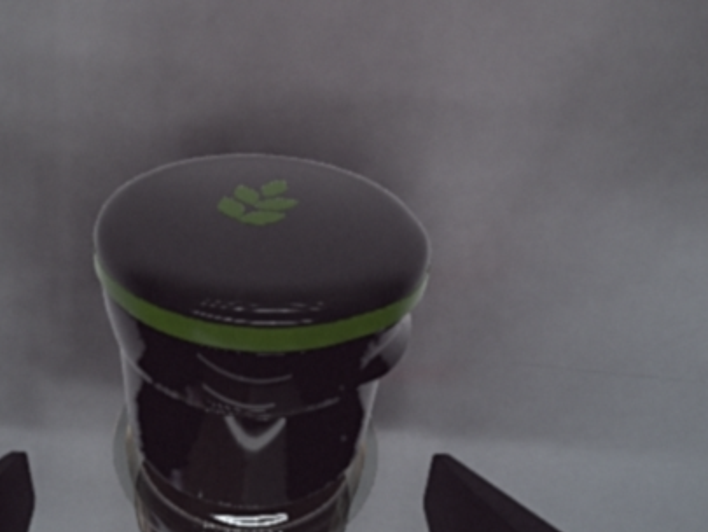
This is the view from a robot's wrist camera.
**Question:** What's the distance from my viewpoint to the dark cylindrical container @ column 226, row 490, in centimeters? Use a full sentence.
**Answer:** The dark cylindrical container @ column 226, row 490 has a depth from the camera of 6.3 centimeters.

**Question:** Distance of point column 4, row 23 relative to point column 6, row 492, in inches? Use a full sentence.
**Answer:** In the real scene, point column 6, row 492 and point column 4, row 23 are separated by 3.0 inches, point to point.

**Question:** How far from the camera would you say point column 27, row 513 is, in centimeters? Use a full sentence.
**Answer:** Point column 27, row 513 is at a depth of 9.0 centimeters.

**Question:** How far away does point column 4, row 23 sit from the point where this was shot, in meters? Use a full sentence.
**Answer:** From the viewpoint of this photo, point column 4, row 23 is 0.065 meters away.

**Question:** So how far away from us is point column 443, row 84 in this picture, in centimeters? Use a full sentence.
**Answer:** The distance between the lens and point column 443, row 84 is 8.3 centimeters.

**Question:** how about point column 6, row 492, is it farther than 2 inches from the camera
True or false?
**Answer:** true

